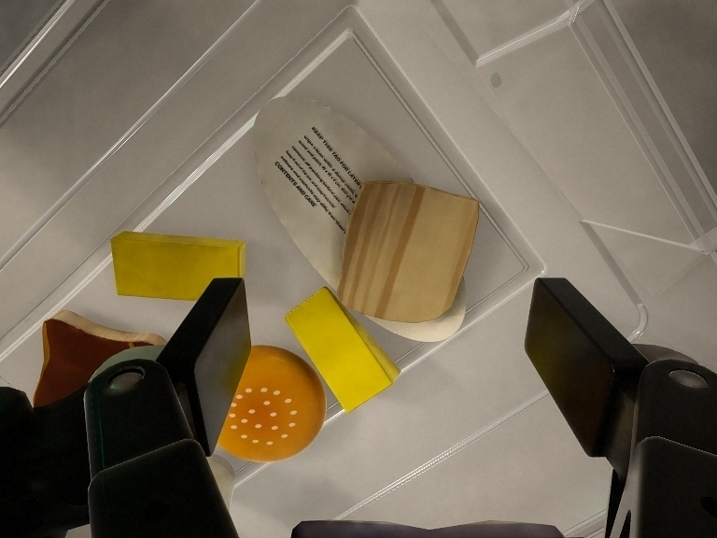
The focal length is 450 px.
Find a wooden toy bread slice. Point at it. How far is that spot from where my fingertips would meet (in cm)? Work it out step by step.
Where the fingertips would meet: at (384, 302), depth ≈ 12.2 cm
Wooden toy bread slice: at (383, 261), depth ≈ 21.6 cm
Forward = object depth - fingertip depth = 21.6 - 12.2 = 9.4 cm
Right of the fingertips ≈ 0.5 cm
Down from the fingertips ≈ -1.2 cm
Straight-line distance = √(forward² + right² + down²) = √(9.4² + 0.5² + (-1.2)²) = 9.5 cm
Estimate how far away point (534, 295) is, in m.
0.110
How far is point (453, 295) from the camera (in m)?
0.223
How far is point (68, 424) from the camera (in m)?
0.067
